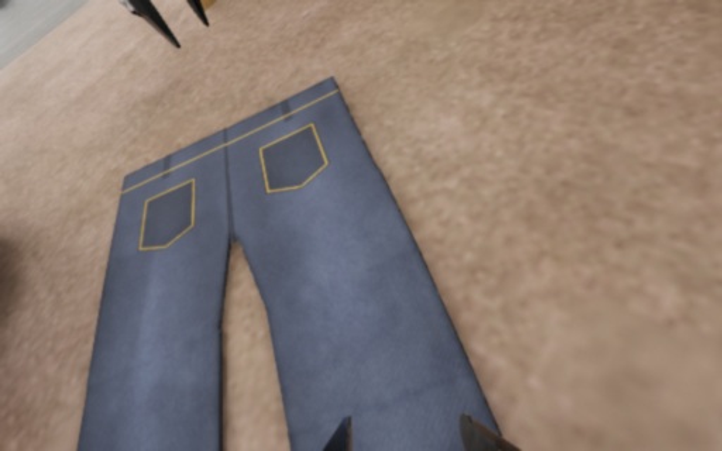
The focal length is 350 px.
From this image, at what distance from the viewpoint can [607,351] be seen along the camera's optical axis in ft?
0.606

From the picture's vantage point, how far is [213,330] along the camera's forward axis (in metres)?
0.265

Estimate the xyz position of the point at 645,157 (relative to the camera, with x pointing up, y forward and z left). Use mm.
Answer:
(46, 232, -191)

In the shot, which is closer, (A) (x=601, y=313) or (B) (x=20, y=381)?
(A) (x=601, y=313)

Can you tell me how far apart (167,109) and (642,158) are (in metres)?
0.536

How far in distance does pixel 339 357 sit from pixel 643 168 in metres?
0.236

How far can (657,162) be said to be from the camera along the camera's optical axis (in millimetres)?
227

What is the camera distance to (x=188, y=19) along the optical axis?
63.3 centimetres

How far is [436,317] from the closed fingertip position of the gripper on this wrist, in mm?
120

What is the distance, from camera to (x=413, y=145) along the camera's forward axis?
0.302 m

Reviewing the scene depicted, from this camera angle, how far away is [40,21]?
3.277ft

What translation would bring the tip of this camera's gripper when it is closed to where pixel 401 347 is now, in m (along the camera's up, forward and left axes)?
(-0.017, 0.112, -0.012)

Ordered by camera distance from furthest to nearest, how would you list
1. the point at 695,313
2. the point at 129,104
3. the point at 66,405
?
1. the point at 129,104
2. the point at 66,405
3. the point at 695,313

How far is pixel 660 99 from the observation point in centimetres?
25.0

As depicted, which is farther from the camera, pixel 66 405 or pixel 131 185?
pixel 131 185

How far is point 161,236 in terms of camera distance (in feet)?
1.117

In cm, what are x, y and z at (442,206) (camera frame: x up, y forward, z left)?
(1.4, 26.2, -6.2)

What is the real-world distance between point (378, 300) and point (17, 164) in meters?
0.655

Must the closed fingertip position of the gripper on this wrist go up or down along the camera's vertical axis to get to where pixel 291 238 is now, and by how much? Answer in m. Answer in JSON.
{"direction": "up", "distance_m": 0.048}

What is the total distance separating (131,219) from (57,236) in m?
0.121

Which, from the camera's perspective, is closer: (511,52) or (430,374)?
(430,374)

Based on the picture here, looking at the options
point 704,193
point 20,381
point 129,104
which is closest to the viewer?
point 704,193

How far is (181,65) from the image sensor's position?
21.27 inches

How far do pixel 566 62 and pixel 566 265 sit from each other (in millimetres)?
190

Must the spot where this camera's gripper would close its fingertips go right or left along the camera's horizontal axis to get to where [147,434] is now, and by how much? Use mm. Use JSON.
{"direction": "left", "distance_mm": 161}

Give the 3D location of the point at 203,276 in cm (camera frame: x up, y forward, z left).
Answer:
(-4.4, 29.6, 13.5)

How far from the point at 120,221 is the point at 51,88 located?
53.4 centimetres
